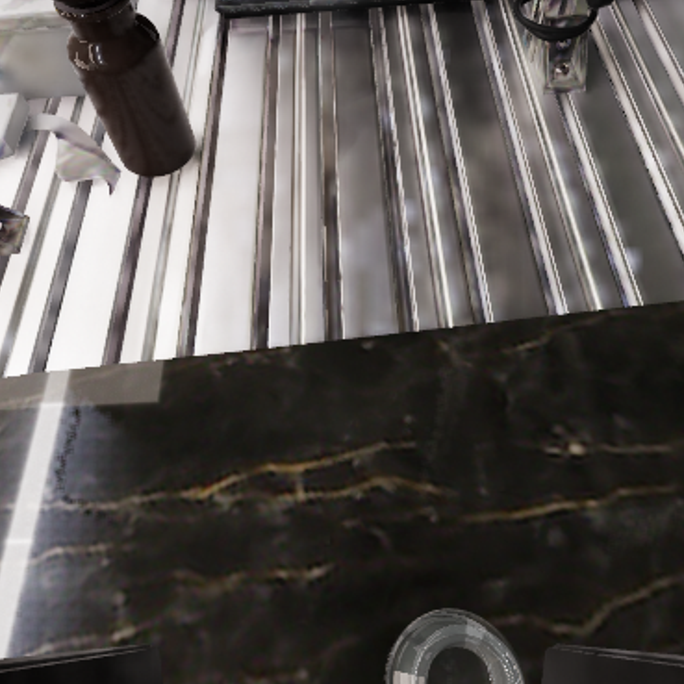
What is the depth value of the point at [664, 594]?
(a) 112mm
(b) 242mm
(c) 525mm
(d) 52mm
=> b
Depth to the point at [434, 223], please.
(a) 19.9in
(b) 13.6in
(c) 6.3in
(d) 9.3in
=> b
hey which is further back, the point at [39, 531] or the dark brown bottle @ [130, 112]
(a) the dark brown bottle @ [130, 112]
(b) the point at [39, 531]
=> a
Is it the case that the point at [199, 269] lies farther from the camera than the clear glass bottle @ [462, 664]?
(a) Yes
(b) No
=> a
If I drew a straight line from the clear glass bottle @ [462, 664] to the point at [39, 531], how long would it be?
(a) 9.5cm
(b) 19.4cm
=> b
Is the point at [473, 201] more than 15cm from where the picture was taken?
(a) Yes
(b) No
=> a
